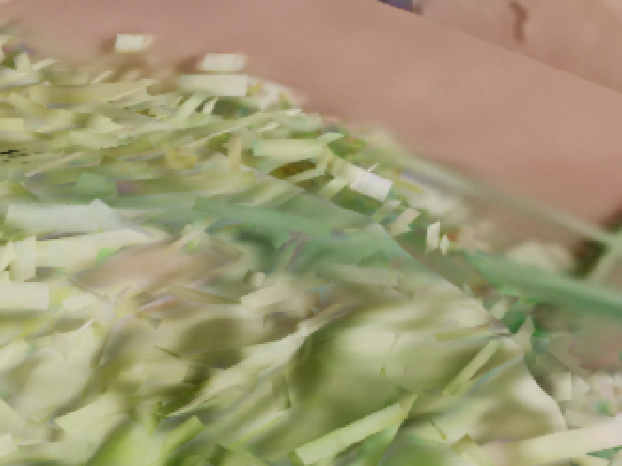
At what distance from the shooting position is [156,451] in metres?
0.214

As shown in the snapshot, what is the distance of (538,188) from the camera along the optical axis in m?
0.325

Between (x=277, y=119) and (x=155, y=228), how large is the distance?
2.50 inches

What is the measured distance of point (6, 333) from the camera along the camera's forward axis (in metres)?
0.236

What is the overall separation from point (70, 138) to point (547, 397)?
0.123 metres

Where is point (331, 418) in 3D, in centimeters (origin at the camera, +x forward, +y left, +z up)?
(23.0, -0.4, -3.3)

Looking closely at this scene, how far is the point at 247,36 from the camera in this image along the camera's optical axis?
1.251 ft

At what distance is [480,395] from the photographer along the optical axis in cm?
24.7

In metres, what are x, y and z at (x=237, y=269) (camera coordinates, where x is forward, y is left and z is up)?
(0.262, 0.014, -0.007)

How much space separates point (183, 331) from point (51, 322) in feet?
0.074

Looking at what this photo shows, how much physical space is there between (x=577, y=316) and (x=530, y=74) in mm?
95

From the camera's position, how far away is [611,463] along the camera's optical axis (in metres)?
0.252

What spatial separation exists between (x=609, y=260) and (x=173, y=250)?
10.7 cm

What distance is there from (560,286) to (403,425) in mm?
80

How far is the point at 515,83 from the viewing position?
35.9cm

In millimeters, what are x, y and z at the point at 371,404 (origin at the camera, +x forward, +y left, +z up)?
(234, -11, -31)

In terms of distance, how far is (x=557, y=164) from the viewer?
13.06 inches

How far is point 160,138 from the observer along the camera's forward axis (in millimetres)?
317
